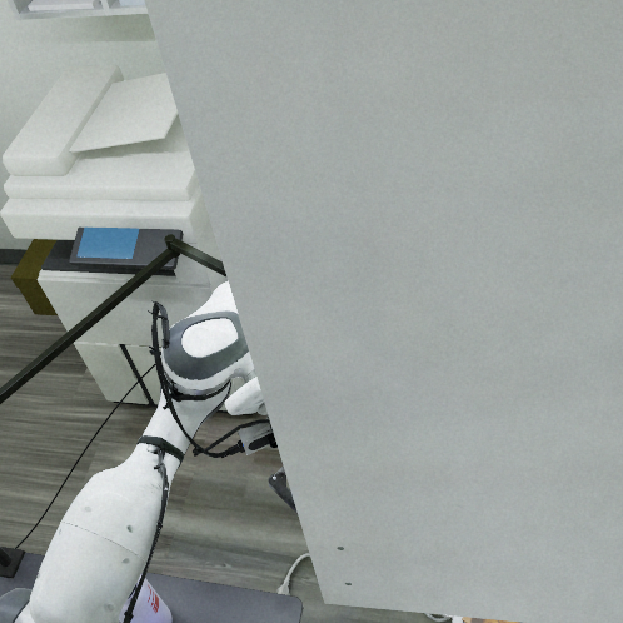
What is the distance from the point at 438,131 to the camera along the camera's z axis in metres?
0.40

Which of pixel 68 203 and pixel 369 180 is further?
pixel 68 203

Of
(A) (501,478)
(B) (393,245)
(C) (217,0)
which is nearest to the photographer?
(C) (217,0)

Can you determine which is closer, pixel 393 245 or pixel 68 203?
pixel 393 245

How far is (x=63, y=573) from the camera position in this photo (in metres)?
0.76

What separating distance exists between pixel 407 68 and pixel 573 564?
597mm

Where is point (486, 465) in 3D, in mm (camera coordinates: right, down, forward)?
(152, 135, 644)

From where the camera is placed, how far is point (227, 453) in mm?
993

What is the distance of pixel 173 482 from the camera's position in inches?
104.05

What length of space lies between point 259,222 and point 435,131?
12.4 cm

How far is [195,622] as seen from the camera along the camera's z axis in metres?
1.55

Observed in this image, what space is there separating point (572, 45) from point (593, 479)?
1.347 ft

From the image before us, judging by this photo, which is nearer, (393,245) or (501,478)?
(393,245)

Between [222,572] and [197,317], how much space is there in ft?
5.59

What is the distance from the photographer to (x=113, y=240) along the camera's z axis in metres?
2.09

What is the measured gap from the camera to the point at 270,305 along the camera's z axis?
51.8 cm

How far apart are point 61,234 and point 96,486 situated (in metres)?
1.51

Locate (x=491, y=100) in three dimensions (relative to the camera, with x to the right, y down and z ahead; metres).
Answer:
(0.091, -0.107, 0.379)

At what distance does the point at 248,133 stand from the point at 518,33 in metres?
0.15

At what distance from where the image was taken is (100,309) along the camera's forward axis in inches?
63.04

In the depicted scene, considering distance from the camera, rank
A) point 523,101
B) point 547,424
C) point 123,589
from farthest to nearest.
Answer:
point 123,589
point 547,424
point 523,101

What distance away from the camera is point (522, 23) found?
34.7 centimetres

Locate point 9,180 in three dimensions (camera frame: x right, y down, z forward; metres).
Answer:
(-0.905, -0.392, 2.153)
